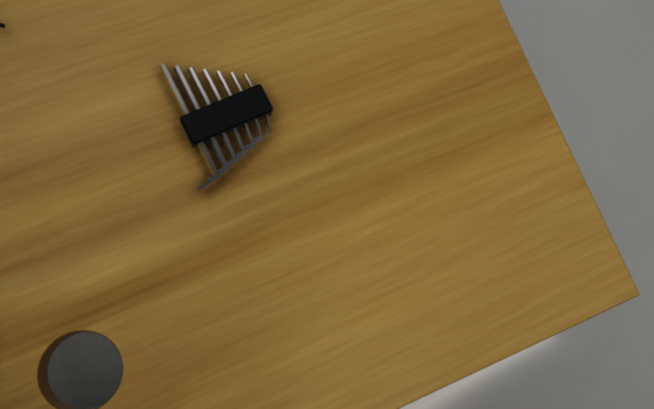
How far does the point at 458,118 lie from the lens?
0.515 meters

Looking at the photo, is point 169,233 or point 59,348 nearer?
point 169,233

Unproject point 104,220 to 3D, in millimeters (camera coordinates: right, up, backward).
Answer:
(-153, -11, -454)

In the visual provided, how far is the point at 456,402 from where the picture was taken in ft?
4.059

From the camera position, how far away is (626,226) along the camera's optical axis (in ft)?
4.493

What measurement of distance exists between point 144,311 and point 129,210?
7.1cm

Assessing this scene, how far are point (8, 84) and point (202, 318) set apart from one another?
0.697 feet

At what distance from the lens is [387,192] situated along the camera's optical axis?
0.493 m

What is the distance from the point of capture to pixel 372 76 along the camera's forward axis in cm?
51.0

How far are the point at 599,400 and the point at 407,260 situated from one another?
3.244ft

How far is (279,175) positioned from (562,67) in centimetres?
111.5

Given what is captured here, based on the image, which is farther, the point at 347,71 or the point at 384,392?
the point at 347,71

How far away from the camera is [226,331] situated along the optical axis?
453 millimetres

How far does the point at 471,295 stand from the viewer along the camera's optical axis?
1.602 ft

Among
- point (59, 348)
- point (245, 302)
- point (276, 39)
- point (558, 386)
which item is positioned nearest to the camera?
point (245, 302)

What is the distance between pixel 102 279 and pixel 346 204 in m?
0.178

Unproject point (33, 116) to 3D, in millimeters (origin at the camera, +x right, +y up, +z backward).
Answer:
(-205, 61, -460)

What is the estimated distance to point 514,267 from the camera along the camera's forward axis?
0.499 meters

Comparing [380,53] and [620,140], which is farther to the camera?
[620,140]

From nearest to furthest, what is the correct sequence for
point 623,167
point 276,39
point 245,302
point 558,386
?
point 245,302, point 276,39, point 558,386, point 623,167

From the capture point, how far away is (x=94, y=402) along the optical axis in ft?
3.713

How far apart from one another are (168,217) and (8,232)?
0.342 feet

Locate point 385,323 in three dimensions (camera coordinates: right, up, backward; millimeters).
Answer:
(42, -85, -473)
